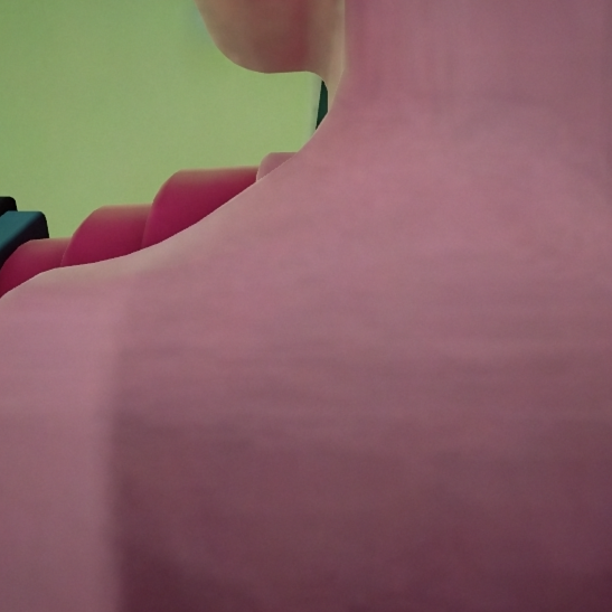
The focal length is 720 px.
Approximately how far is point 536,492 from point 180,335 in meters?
0.015

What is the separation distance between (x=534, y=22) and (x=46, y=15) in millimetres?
142

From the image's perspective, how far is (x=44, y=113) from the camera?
6.07 inches

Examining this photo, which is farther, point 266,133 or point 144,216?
point 266,133

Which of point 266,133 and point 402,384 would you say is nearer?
point 402,384

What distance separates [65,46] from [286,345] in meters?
0.144

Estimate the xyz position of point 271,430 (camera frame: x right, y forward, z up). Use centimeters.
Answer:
(-0.1, 2.8, -0.5)

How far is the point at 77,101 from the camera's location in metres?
0.154

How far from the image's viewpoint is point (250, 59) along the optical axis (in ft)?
0.225

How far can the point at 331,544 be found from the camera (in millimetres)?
28

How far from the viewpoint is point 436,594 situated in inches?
1.11

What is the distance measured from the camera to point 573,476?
2.7 cm

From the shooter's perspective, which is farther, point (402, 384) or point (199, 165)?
point (199, 165)

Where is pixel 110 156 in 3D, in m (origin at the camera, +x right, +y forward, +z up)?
(-0.042, 0.156, 0.032)

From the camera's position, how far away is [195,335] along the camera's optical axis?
29 millimetres

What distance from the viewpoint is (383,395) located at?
0.028 metres

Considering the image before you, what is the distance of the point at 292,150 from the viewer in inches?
6.11

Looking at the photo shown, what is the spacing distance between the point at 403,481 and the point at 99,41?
0.147 metres

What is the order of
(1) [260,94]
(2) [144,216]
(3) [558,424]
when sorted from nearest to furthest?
1. (3) [558,424]
2. (2) [144,216]
3. (1) [260,94]

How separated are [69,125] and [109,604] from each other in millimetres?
141

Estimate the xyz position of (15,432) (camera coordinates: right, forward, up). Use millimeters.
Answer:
(-12, 30, -5)

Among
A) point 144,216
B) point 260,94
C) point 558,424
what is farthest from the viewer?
point 260,94

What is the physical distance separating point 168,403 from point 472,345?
0.012 meters
